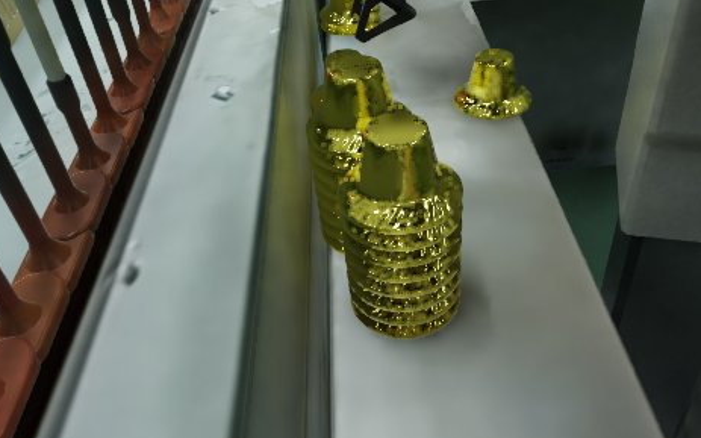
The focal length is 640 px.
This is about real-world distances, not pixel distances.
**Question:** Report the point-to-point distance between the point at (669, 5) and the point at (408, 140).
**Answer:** 249 millimetres.

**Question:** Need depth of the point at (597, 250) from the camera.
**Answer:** 1570 millimetres.

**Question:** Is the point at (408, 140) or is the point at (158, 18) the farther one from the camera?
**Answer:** The point at (158, 18).

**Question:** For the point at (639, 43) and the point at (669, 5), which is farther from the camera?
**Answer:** The point at (639, 43).

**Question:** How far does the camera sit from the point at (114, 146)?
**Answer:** 487 millimetres.

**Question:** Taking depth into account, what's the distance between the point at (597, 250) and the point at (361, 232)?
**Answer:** 1212 millimetres.

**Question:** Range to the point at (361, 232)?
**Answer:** 516 millimetres.

